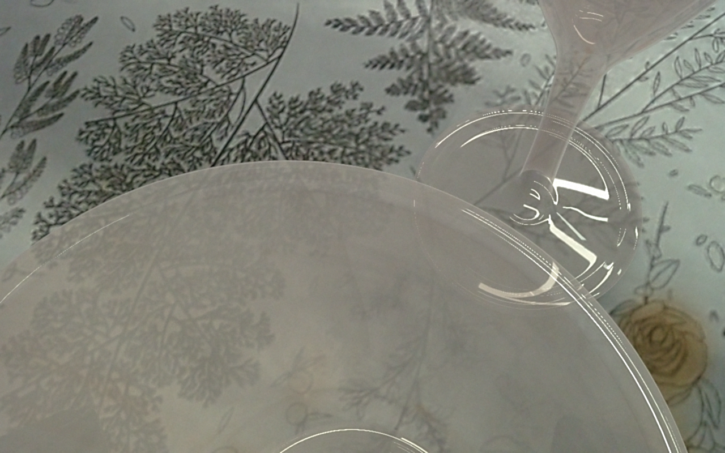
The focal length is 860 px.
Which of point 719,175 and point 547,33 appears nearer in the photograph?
point 719,175

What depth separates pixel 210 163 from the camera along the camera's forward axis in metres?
0.27

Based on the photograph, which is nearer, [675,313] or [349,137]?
[675,313]

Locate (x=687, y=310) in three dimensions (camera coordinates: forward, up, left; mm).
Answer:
(249, -24, -94)

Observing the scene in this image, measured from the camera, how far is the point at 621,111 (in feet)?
0.90

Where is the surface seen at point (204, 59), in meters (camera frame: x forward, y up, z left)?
(0.284, 0.055, 0.052)

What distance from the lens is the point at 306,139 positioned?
272 mm

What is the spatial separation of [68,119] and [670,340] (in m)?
0.20

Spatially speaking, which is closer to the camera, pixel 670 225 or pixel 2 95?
pixel 670 225

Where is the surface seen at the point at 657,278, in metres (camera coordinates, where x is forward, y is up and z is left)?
(0.253, -0.015, -0.087)

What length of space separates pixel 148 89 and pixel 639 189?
0.522ft

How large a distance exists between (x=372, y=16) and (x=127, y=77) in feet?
0.28

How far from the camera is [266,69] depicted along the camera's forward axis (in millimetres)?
282

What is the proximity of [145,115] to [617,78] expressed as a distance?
153 millimetres

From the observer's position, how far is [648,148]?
0.27m

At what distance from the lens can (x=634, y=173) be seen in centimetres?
26.6

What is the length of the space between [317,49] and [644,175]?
4.43 inches

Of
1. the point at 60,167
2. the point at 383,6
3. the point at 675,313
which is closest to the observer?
the point at 675,313

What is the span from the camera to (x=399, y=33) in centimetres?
28.7

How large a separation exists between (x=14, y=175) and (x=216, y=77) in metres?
0.07

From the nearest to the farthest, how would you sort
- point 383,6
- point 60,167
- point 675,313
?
1. point 675,313
2. point 60,167
3. point 383,6

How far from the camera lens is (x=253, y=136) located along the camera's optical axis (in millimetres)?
273

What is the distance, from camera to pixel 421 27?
0.29 m
